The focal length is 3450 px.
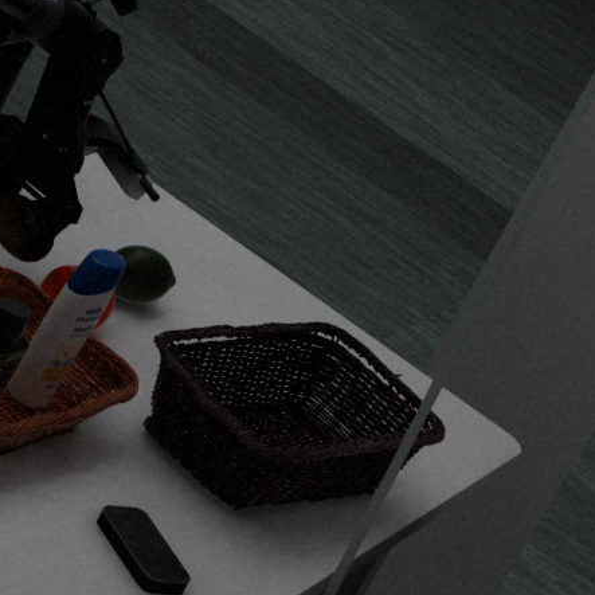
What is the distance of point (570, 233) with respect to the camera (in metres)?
4.247

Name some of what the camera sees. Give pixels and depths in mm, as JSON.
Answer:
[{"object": "dark brown wicker basket", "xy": [361, 455], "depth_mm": 3425}, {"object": "white shampoo bottle", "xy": [42, 386], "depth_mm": 3311}, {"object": "black whiteboard eraser", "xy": [151, 554], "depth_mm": 3193}]

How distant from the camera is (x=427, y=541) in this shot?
436.0cm

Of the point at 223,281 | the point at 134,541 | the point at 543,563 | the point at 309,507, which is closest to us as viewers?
the point at 134,541

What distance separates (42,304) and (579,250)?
3.311 feet

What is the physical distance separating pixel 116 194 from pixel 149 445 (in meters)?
0.535

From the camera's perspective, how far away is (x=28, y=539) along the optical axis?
3152mm

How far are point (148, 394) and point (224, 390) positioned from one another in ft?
0.376

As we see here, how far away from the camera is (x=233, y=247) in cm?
389.3

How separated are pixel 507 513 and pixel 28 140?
100.4 centimetres

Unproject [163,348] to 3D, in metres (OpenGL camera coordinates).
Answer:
(-0.131, -0.050, -3.365)

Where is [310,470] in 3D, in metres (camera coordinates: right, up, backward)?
(0.013, -0.170, -3.378)

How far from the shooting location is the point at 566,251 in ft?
13.923

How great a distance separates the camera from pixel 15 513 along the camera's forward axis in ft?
10.431

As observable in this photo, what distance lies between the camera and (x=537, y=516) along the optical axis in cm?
414.2

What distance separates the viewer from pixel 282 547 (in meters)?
3.357

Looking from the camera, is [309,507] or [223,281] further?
[223,281]

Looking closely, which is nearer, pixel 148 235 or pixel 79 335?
pixel 79 335
